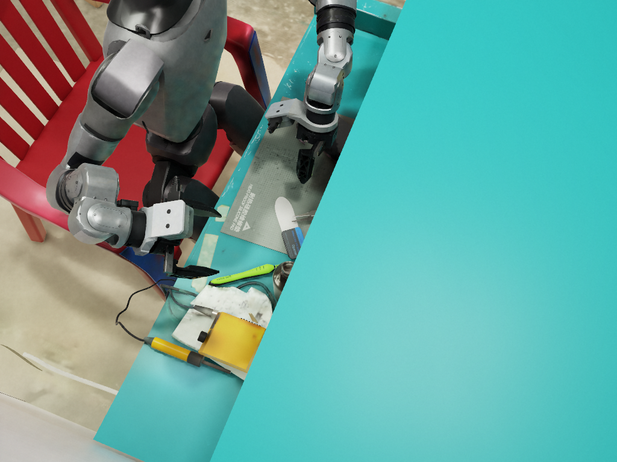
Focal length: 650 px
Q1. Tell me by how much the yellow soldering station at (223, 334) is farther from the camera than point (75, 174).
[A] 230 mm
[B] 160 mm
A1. [A]

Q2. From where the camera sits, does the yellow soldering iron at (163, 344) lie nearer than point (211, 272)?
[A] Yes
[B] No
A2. [B]

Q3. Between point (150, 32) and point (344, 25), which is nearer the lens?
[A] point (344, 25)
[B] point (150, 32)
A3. [B]

